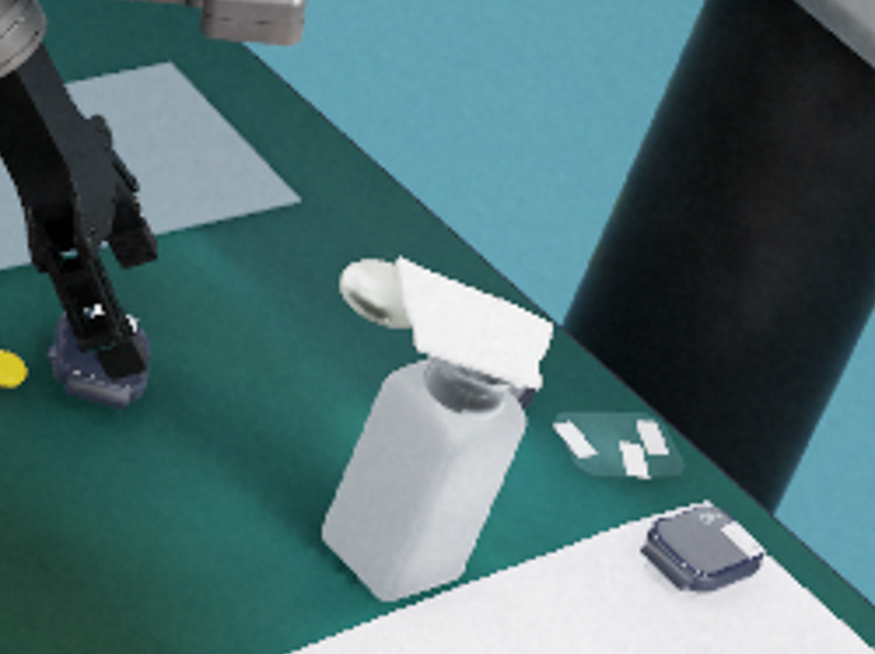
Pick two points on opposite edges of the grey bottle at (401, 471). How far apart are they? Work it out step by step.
True size ≈ 6.3 cm
Edges: (354, 451), (489, 509)
Apparent size = √((489 - 354)² + (509 - 451)²) = 147 px
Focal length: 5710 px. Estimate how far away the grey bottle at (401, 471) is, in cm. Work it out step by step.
Depth = focal length × true size / apparent size = 5710 × 6.3 / 147 = 244.7 cm
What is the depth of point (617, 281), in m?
2.620
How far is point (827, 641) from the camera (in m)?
2.478
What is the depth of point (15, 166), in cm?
236.9
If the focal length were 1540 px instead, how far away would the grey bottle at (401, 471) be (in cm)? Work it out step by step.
Depth = focal length × true size / apparent size = 1540 × 6.3 / 147 = 66.0 cm
